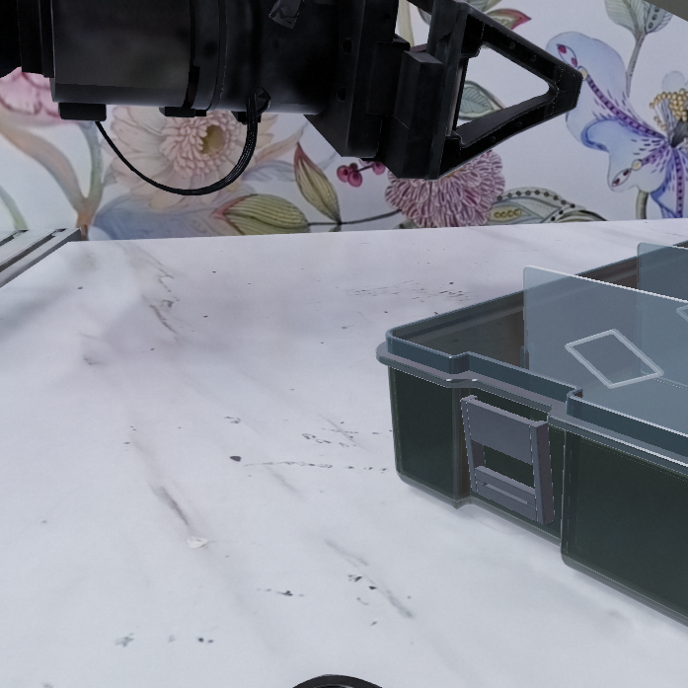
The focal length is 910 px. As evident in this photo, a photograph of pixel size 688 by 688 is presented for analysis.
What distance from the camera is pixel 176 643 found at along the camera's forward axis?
0.22m

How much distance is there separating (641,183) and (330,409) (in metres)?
0.45

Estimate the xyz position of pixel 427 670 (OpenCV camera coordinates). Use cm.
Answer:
(1.9, 7.4, 20.4)

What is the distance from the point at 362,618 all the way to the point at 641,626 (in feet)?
0.22

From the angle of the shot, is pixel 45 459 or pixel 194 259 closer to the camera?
pixel 45 459

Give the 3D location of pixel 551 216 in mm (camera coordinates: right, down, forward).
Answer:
(163, -100, 710)

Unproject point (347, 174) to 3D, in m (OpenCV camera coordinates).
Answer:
(0.004, -0.131, 0.709)

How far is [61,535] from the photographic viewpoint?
0.899 feet

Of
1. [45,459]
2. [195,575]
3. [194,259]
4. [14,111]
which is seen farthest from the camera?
[14,111]

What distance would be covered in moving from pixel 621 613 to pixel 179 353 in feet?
0.85

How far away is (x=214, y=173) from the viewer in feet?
2.35

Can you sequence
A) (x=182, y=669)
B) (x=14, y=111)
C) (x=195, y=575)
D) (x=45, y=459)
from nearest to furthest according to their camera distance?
(x=182, y=669) → (x=195, y=575) → (x=45, y=459) → (x=14, y=111)

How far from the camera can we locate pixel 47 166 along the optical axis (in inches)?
28.32

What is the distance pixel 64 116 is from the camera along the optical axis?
0.36 m

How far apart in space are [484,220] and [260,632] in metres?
0.54

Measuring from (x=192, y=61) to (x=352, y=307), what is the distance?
166 mm

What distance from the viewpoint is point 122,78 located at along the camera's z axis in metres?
0.35

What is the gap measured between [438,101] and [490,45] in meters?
0.03

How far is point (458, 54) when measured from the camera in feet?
1.09

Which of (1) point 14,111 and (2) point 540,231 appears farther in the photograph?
(1) point 14,111

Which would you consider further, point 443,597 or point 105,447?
point 105,447

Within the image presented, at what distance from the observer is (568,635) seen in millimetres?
213

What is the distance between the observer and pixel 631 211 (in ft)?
2.31
